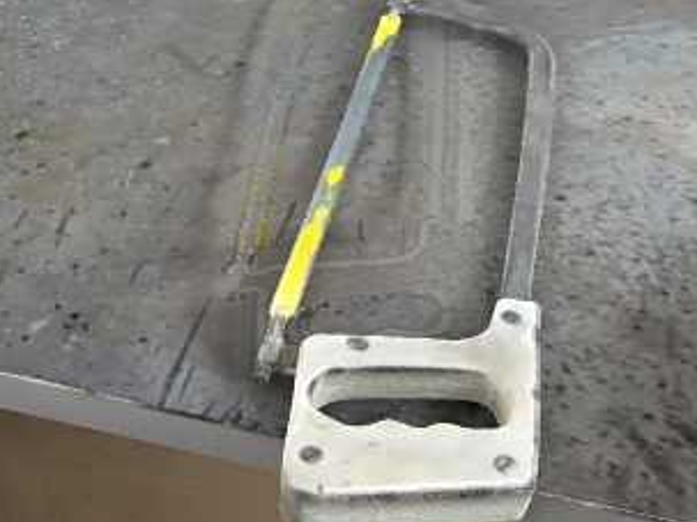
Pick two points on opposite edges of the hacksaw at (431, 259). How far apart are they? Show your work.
Actual size ≈ 12.2 cm
Edges: (290, 253), (533, 264)
Size in pixels = sqrt((533 - 290)^2 + (264 - 253)^2) = 243 px
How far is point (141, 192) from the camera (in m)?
0.533
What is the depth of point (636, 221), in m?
0.516
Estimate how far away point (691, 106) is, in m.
0.593
